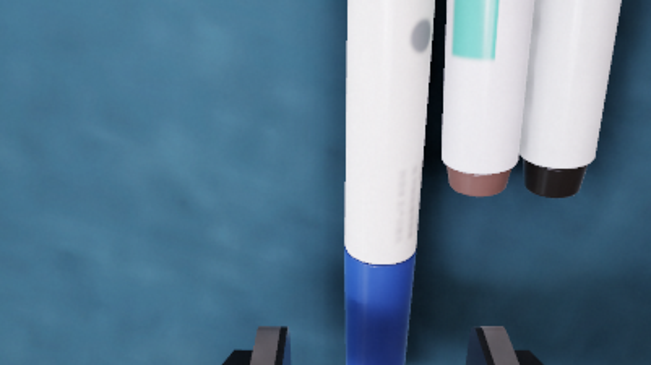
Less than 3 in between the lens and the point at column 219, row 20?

no

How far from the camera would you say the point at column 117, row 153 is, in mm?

147 mm

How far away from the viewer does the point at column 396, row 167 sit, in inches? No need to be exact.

5 in

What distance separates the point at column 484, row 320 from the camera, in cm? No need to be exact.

17 cm

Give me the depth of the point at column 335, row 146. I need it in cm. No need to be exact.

15 cm

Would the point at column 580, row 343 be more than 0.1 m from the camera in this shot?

yes

